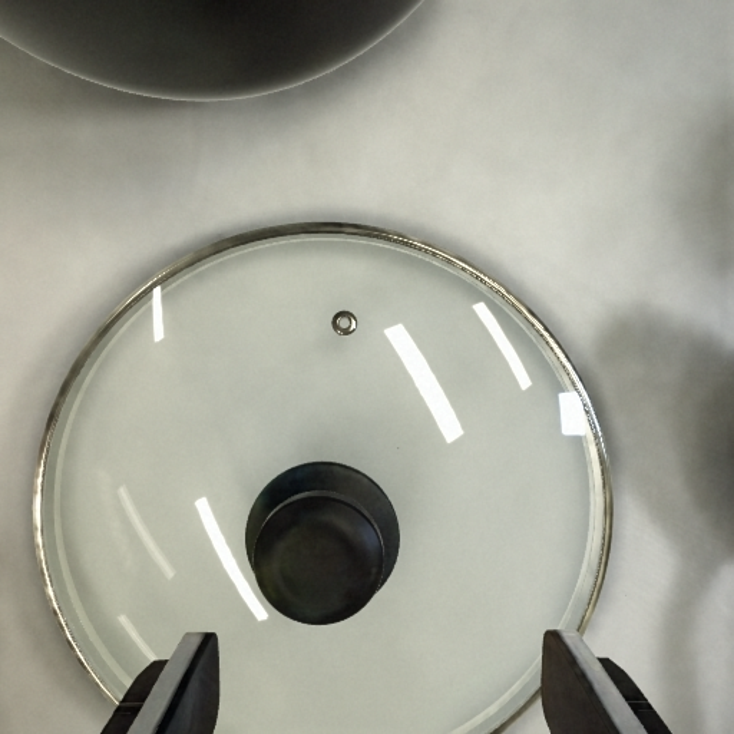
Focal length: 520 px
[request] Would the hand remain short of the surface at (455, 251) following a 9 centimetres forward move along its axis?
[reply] yep
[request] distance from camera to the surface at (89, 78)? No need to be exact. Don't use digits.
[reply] eighteen centimetres
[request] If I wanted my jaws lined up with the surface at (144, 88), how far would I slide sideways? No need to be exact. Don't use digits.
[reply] left by eight centimetres
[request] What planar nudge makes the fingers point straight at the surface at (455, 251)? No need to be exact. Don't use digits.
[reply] right by four centimetres; up by eleven centimetres
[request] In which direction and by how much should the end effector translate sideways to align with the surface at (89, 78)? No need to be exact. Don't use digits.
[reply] left by ten centimetres
